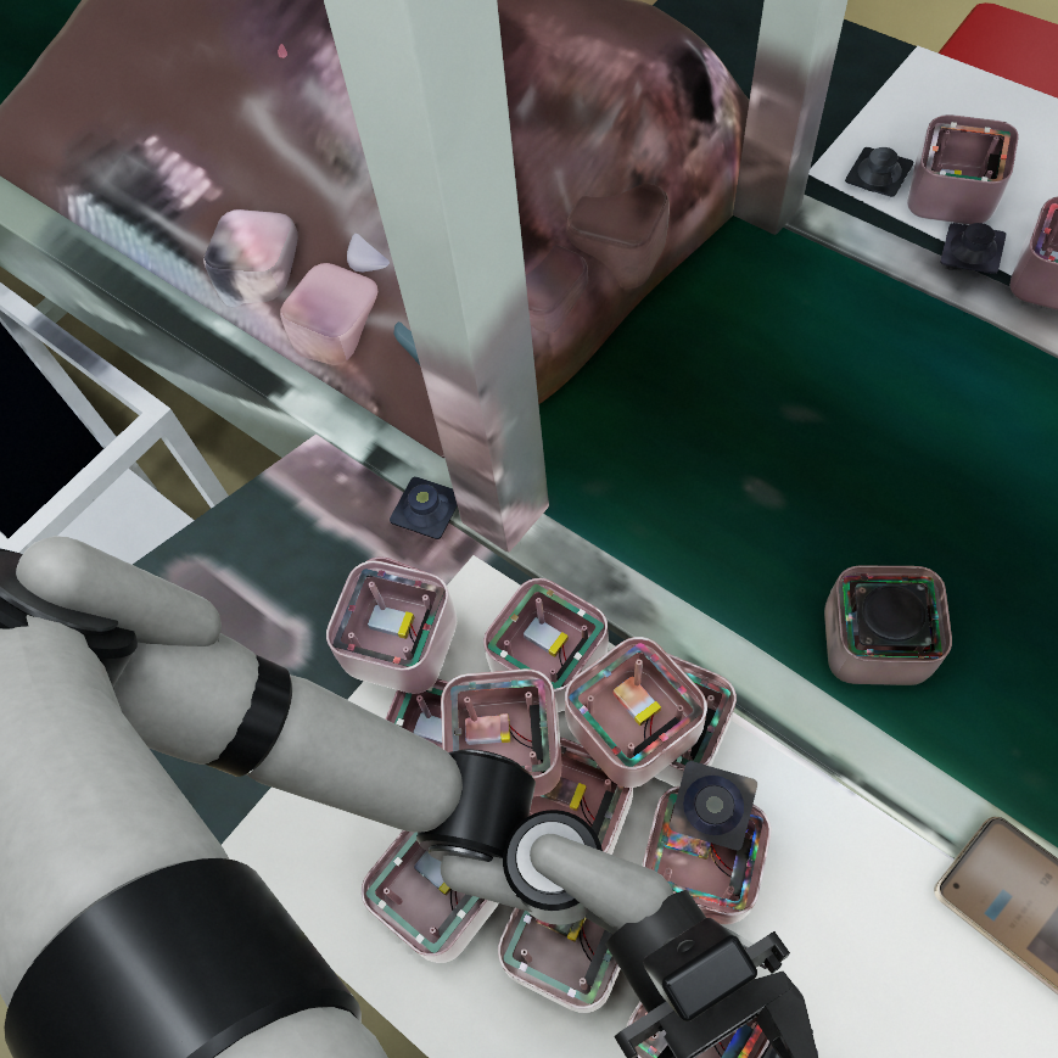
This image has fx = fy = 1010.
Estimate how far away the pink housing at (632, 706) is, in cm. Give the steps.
Physical span: about 9.1 cm
Edge pixels: (595, 662), (676, 759)
Apparent span = sqrt((676 - 595)^2 + (759 - 662)^2) = 126 px
Depth = focal length * physical span / apparent span = 1010 * 9.1 / 126 = 72.9 cm
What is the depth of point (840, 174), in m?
1.042
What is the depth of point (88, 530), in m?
1.626
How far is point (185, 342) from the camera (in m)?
1.055
